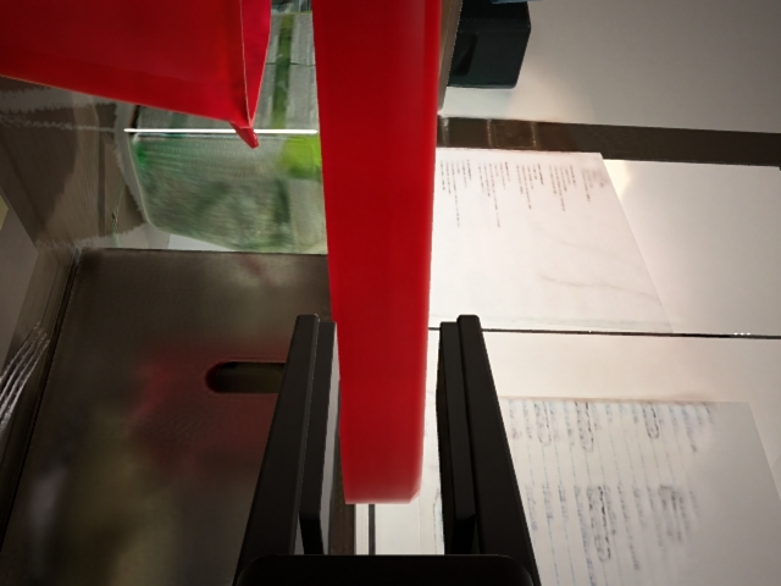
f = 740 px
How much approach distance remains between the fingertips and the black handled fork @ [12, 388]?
13.8 cm.
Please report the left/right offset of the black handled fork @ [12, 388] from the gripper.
Left 18.0 cm.
